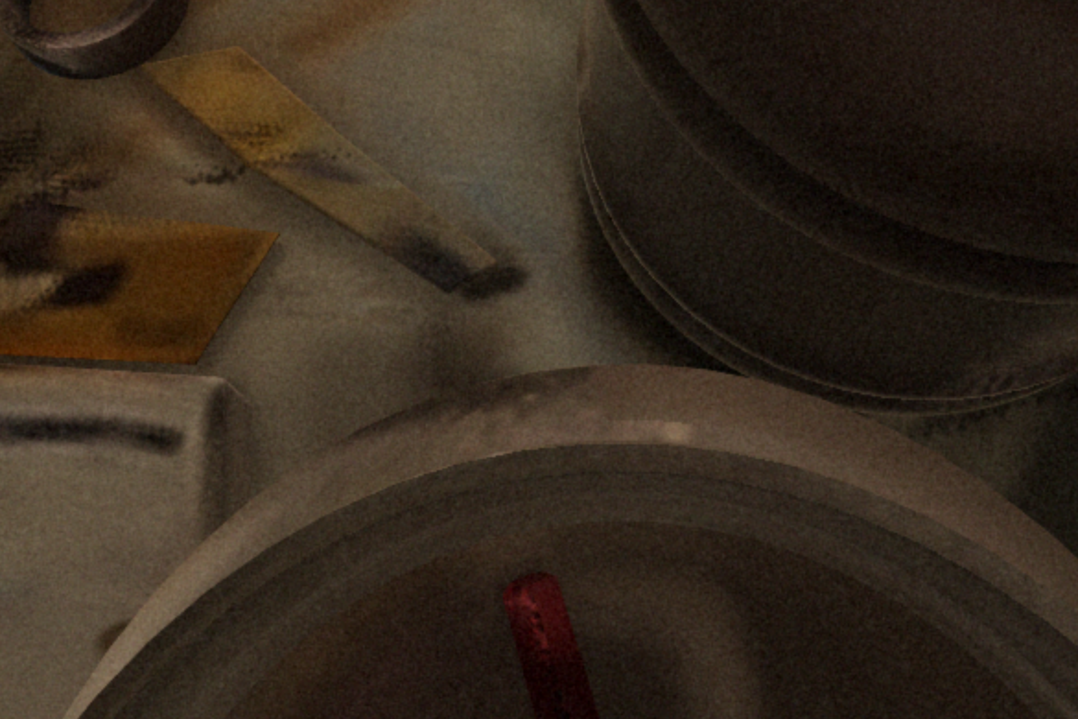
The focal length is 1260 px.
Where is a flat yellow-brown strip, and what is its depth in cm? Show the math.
Pixel: (216, 104)
Endpoints: (294, 197), (344, 136)
Size in the image = √((344 − 294)² + (197 − 136)²) = 79 px
Real size ≈ 2.0 cm
Depth = focal length × real size ÷ size in the image = 1260 × 2.0 ÷ 79 = 31.9 cm
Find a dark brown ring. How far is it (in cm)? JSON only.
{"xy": [85, 59], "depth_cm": 32.7}
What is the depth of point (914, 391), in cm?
26.5
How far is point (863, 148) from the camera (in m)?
0.167
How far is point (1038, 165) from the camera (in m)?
0.157
